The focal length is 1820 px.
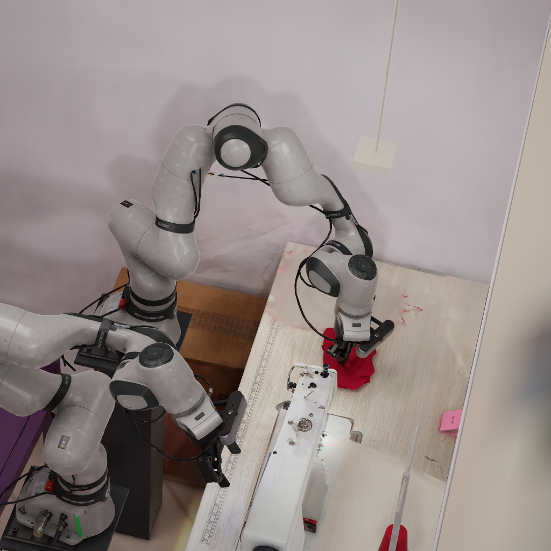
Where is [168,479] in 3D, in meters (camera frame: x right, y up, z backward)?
(-0.305, -0.584, -5.207)

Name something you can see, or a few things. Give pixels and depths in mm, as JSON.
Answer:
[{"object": "white sewing machine", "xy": [289, 485], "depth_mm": 4004}]

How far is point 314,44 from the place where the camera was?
430.2 centimetres

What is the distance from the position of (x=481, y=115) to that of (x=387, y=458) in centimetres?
84.8

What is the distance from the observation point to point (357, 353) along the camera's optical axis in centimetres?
431.4

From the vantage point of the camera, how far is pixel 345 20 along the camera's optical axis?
4226 mm

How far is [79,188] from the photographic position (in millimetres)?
4854

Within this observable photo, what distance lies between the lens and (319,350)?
4.56 meters

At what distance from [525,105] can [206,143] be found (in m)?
0.77

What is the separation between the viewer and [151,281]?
4.33 metres

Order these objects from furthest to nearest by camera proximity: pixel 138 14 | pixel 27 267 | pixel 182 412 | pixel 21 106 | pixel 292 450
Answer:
pixel 27 267 → pixel 21 106 → pixel 138 14 → pixel 292 450 → pixel 182 412

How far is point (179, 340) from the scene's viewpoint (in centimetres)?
454.3

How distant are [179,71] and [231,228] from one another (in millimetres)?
535

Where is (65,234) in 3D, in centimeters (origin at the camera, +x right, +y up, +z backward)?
(-57.6, 11.3, -500.0)

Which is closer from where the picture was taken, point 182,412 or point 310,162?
point 182,412

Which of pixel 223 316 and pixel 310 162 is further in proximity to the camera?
pixel 223 316

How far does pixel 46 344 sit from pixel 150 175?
1174 millimetres

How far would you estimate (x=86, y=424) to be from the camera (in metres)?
3.85
